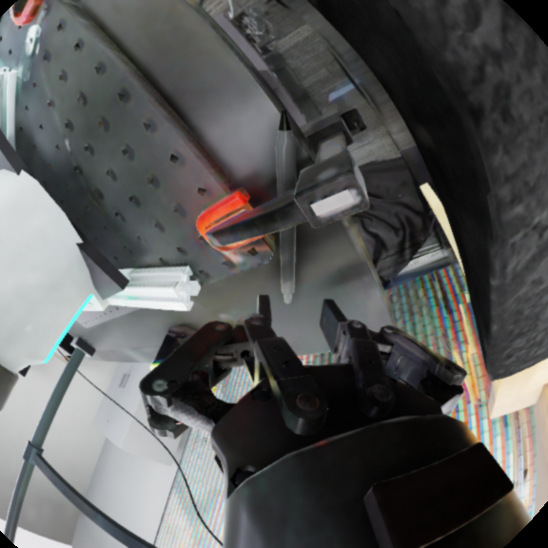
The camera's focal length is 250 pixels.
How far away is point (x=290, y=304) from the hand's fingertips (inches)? 1.8 inches
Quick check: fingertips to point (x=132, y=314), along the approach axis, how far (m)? 0.139 metres
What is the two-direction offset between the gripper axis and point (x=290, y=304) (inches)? 0.2 inches to the right; 0.6 inches down
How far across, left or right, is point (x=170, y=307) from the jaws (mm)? 94 millimetres to the left
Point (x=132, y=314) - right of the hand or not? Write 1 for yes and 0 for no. 0
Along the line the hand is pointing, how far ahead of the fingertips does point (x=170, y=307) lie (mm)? 18 millimetres
